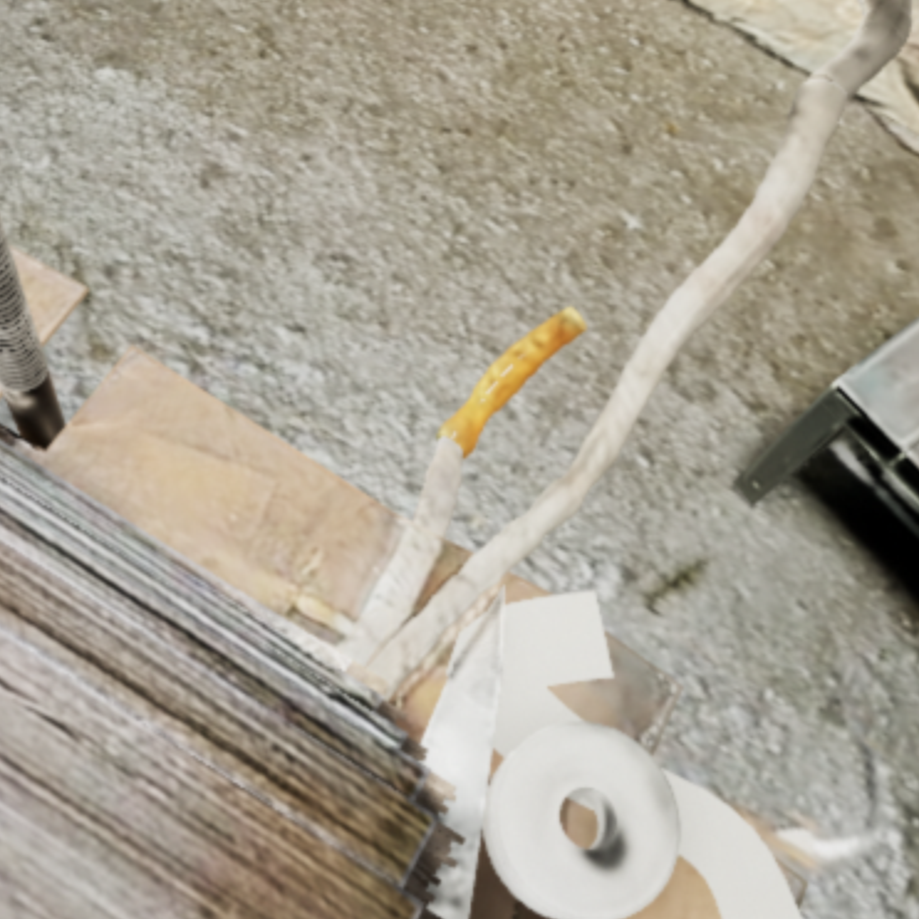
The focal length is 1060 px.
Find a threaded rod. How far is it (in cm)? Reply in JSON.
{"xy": [35, 400], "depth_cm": 24.8}
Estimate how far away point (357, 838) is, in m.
0.155
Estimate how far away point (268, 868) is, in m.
0.143
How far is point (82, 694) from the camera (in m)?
0.152
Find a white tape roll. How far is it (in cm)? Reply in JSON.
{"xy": [526, 838], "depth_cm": 21.0}
